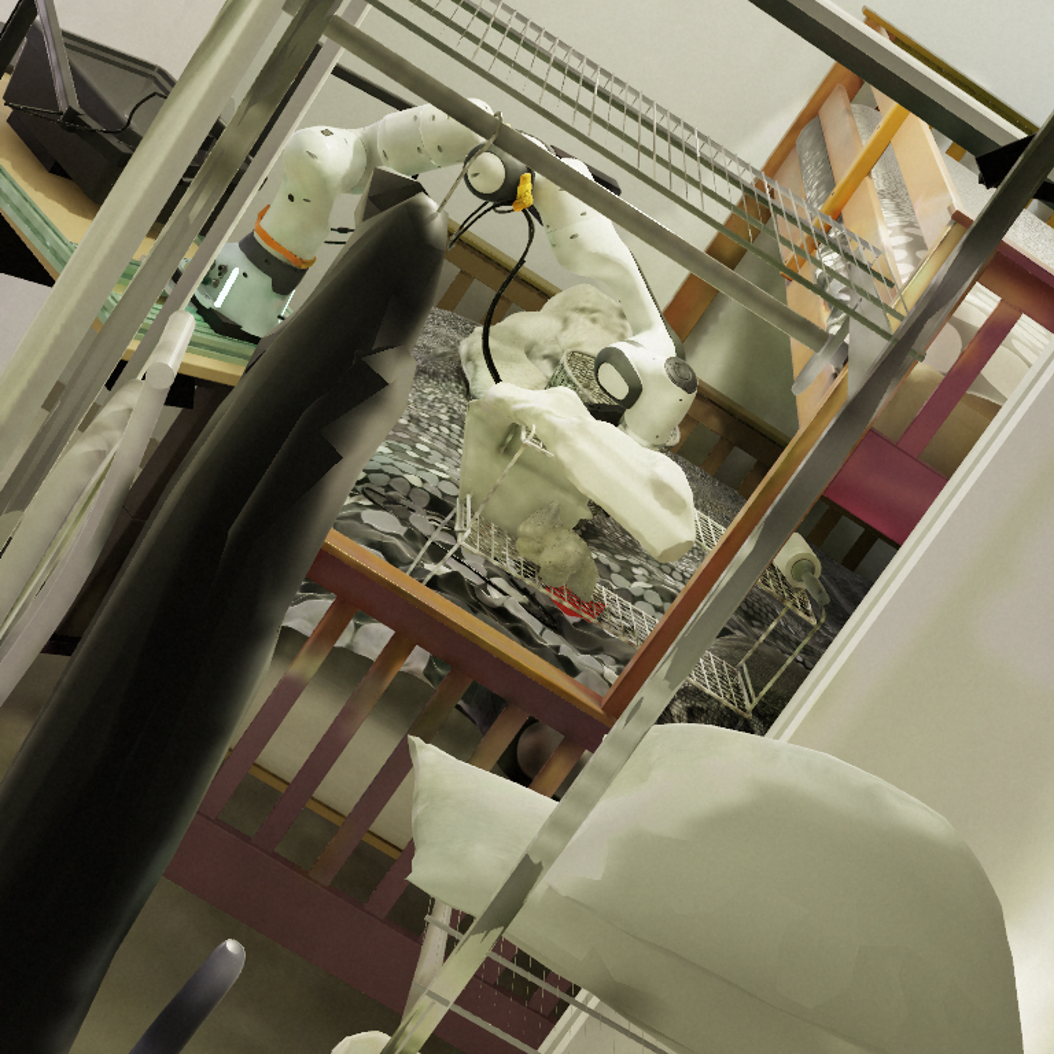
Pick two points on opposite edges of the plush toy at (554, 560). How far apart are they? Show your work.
Actual size: about 8.7 cm
Edges: (538, 572), (584, 541)
Apparent size = sqrt((584 - 538)^2 + (572 - 541)^2) = 55 px
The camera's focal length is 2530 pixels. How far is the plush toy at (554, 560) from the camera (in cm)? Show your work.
Distance = focal length * actual size / apparent size = 2530 * 8.7 / 55 = 400.2 cm
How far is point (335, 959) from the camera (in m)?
3.88
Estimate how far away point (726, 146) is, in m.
5.68
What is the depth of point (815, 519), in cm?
596.8
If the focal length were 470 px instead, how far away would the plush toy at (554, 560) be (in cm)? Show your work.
Distance = focal length * actual size / apparent size = 470 * 8.7 / 55 = 74.3 cm
